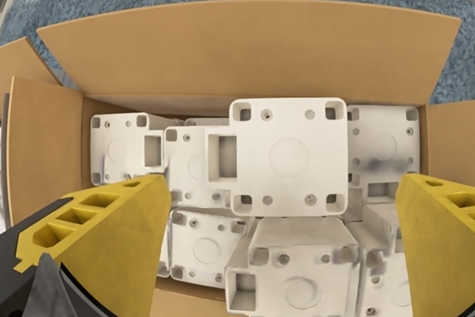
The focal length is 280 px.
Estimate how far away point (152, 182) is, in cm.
9.1
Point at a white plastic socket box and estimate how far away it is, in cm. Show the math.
Location: (273, 173)
Opposite edges: (205, 157), (347, 157)
Apparent size = 347 - 205 = 142 px
Actual size ≈ 7.5 cm
Depth = focal length * actual size / apparent size = 280 * 7.5 / 142 = 14.8 cm
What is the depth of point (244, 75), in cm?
17.7
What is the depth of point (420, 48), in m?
0.14
